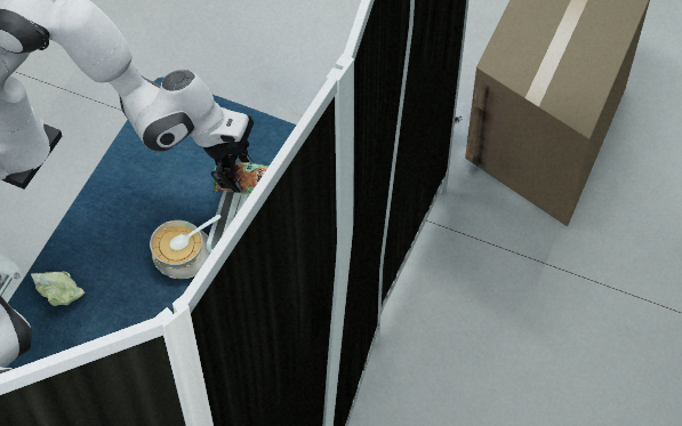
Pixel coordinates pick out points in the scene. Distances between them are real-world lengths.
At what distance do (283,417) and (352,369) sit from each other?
2.680ft

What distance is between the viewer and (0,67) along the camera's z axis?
2893 mm

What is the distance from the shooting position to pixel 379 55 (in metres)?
2.34

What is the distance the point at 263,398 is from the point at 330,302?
11.02 inches

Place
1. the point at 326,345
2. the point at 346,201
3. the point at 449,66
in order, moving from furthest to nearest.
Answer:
1. the point at 449,66
2. the point at 326,345
3. the point at 346,201

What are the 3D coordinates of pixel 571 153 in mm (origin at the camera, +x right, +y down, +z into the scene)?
(630, -162, 3697)

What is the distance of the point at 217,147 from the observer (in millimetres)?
2949

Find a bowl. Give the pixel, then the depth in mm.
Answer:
(192,259), 3004 mm

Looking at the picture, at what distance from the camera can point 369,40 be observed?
7.177 feet

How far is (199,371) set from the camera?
1947 millimetres

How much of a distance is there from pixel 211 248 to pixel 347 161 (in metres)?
0.92

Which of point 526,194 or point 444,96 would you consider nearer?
point 444,96

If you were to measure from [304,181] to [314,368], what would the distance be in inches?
27.68

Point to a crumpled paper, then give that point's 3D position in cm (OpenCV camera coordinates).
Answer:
(62, 295), at (-61.4, 18.1, 297.8)

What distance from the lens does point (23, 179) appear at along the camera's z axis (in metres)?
3.16

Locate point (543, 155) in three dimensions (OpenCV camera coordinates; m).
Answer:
(0.568, -0.160, 3.800)

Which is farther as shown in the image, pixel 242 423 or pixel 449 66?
pixel 449 66

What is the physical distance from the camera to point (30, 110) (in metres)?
3.08

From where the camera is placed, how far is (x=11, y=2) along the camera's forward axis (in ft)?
8.50

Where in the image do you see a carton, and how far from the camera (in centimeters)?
(569, 78), 370.8 centimeters
